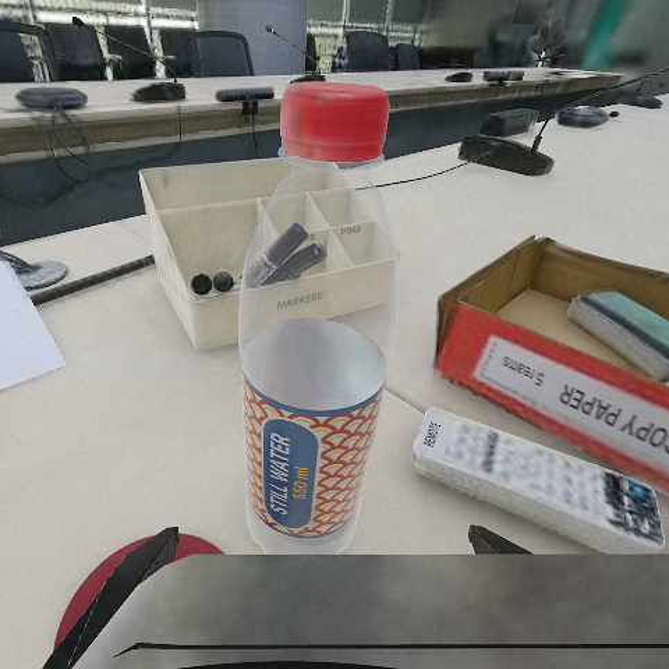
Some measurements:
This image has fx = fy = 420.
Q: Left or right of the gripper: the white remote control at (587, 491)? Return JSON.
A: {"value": "right"}
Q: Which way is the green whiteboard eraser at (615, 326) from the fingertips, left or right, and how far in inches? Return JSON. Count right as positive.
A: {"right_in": 11.4}
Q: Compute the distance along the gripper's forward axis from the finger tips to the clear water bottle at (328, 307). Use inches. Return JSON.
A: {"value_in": 1.3}
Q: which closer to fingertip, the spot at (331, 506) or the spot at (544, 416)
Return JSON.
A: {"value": "spot at (331, 506)"}
